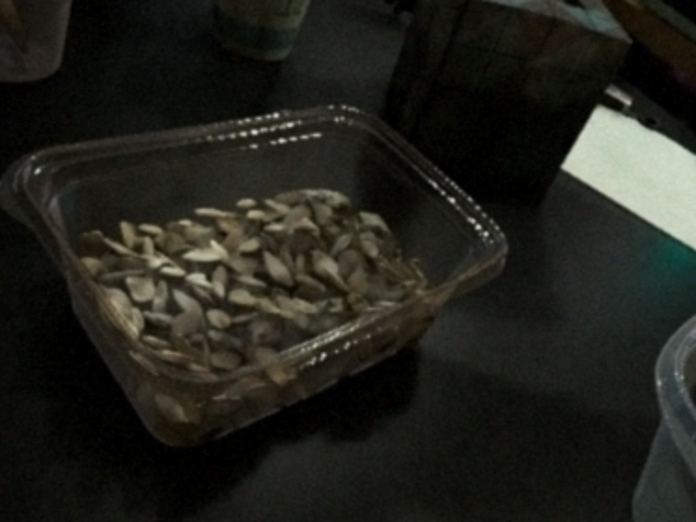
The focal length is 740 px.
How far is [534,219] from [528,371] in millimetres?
145

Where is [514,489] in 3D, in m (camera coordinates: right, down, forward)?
(0.074, 0.101, 0.333)

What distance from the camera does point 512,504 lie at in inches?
12.88

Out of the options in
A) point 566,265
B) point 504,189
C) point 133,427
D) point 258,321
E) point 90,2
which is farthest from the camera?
point 90,2

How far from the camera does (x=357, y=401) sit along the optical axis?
346mm

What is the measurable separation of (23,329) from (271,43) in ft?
0.97

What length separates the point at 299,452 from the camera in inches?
12.57

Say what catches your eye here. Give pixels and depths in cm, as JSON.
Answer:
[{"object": "flat white napkin", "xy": [648, 172], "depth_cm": 60.0}, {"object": "patterned tissue box", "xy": [476, 96], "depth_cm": 45.1}, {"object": "paper cup", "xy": [262, 21], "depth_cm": 52.7}]

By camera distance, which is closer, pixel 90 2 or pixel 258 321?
pixel 258 321

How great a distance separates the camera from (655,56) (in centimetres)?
78.3

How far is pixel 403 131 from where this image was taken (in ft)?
1.61

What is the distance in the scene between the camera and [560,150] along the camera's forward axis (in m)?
0.48

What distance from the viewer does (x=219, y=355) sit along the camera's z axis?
31.0 cm

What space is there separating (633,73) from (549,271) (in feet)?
1.56

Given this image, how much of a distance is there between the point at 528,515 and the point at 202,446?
0.14 meters

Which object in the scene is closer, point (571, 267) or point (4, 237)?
point (4, 237)

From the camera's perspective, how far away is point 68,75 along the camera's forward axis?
1.544 feet

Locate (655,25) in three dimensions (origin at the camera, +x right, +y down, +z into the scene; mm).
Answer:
(336, -258, 767)
